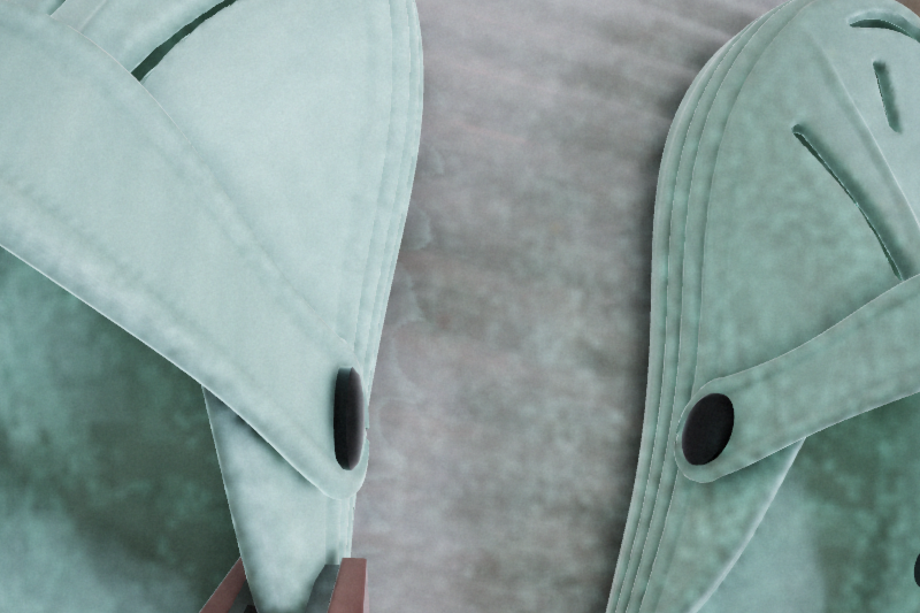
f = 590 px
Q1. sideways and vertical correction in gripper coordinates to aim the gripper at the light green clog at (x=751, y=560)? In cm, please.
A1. right by 10.5 centimeters and down by 2.8 centimeters

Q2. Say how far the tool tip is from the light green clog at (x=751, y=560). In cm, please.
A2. approx. 11.8 centimeters

